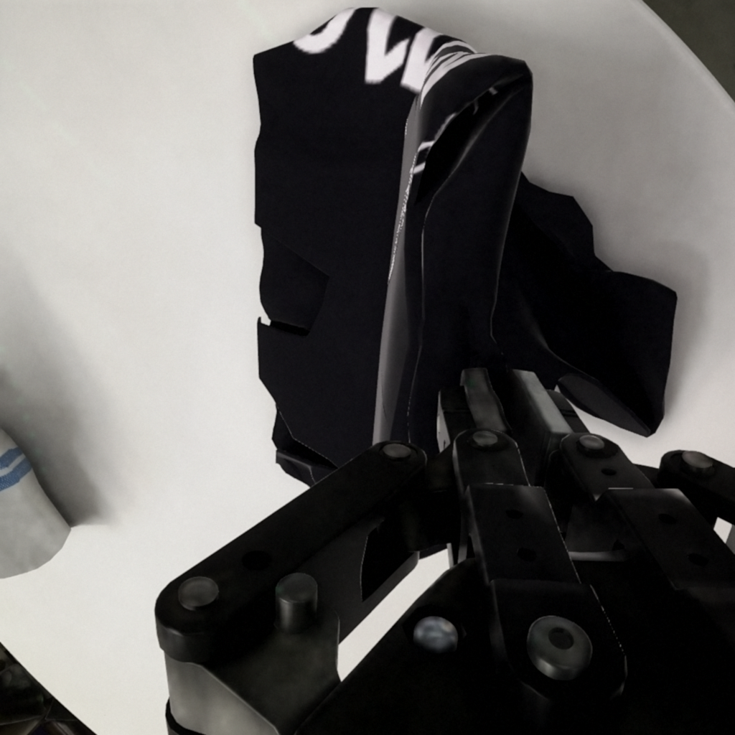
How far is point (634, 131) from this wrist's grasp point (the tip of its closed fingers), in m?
0.148

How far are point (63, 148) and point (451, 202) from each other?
317mm

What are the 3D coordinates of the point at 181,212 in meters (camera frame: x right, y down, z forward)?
(-0.108, -0.090, 0.356)

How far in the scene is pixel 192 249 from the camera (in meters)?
0.365

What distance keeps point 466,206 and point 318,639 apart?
0.108m

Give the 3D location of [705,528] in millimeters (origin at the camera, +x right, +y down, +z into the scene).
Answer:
(50, 24, 91)

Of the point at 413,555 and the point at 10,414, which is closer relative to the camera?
the point at 413,555

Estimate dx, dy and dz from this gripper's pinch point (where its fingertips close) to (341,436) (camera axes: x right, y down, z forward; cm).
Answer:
(-4.7, 2.4, 13.1)

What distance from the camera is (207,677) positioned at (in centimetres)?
7.8

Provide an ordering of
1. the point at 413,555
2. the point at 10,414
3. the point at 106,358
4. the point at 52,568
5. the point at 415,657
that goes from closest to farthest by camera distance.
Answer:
the point at 415,657, the point at 413,555, the point at 106,358, the point at 10,414, the point at 52,568

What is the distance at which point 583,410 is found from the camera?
296mm

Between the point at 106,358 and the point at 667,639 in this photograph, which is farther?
the point at 106,358

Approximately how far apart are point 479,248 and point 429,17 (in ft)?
0.506

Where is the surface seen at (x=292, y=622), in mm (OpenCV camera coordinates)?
(-10, 35, 83)

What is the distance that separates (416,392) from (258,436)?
0.848ft

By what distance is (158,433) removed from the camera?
17.76 inches

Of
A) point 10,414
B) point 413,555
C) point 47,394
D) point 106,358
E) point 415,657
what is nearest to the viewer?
point 415,657

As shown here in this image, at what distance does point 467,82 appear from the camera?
14.4cm

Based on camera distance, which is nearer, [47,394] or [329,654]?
[329,654]

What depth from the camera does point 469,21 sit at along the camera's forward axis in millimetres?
252

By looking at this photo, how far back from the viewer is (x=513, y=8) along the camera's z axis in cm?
24.4

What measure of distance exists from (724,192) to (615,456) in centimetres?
17.5

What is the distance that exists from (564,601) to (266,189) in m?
0.246

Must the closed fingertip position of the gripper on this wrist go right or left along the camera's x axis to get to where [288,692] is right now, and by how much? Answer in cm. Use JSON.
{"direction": "left", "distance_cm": 4.4}

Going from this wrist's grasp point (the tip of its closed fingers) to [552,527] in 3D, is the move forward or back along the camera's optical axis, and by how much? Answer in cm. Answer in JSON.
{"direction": "back", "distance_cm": 7.8}

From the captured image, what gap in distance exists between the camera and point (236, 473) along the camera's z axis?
0.434 metres

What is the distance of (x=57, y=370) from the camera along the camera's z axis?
471mm
